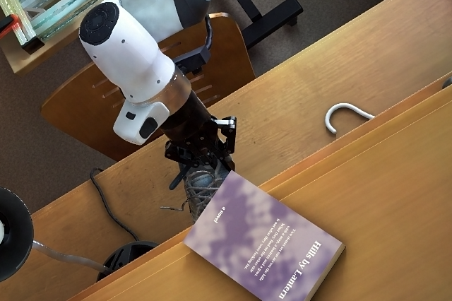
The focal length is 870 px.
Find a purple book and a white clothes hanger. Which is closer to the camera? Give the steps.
Purple book: at (287, 262), depth ≈ 100.8 cm
White clothes hanger: at (335, 107), depth ≈ 152.1 cm
Compare the depths: 100.8 < 152.1
Answer: purple book
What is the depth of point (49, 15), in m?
1.736
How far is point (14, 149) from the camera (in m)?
2.571
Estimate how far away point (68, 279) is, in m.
1.589
